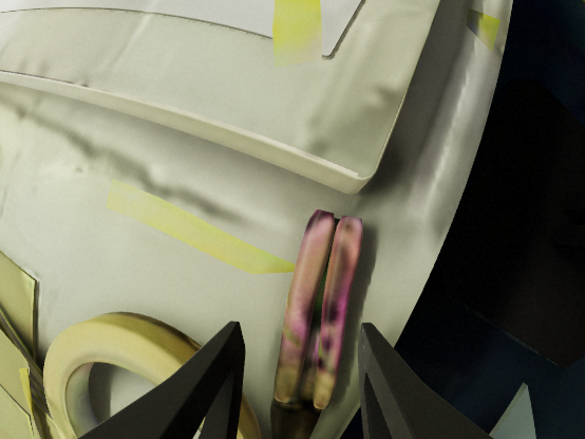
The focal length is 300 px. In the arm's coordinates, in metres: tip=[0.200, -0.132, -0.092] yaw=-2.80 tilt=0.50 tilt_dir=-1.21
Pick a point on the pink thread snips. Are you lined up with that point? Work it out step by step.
Pink thread snips: pixel (318, 310)
Where the gripper would land: (301, 333)
Error right in the image ≈ 0.006 m
Error up in the image ≈ 0.007 m
Image right, in the arm's axes = (cos(yaw), sin(yaw)) = (cos(-2.80), sin(-2.80)) = (-0.942, -0.335)
Image up, in the arm's axes = (-sin(yaw), cos(yaw)) = (0.335, -0.942)
Move = error right * image right + error up * image up = 0.006 * (-0.942, -0.335) + 0.007 * (0.335, -0.942) = (-0.003, -0.009) m
New position = tip + move = (0.200, -0.132) + (-0.003, -0.009) = (0.197, -0.141) m
Length of the move = sqrt((-0.003)^2 + (-0.009)^2) = 0.009 m
Lined up (within 0.02 m)? 0.009 < 0.02, so yes
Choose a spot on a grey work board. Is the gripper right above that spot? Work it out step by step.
Grey work board: pixel (314, 141)
Where the gripper would land: (301, 333)
Error right in the image ≈ 0.005 m
Error up in the image ≈ 0.056 m
Image right, in the arm's axes = (cos(yaw), sin(yaw)) = (cos(-2.80), sin(-2.80)) = (-0.942, -0.335)
Image up, in the arm's axes = (-sin(yaw), cos(yaw)) = (0.335, -0.942)
Move = error right * image right + error up * image up = 0.005 * (-0.942, -0.335) + 0.056 * (0.335, -0.942) = (0.014, -0.054) m
New position = tip + move = (0.200, -0.132) + (0.014, -0.054) = (0.214, -0.186) m
Length of the move = sqrt(0.014^2 + (-0.054)^2) = 0.056 m
Lined up (within 0.02 m)? 0.056 >= 0.02, so no
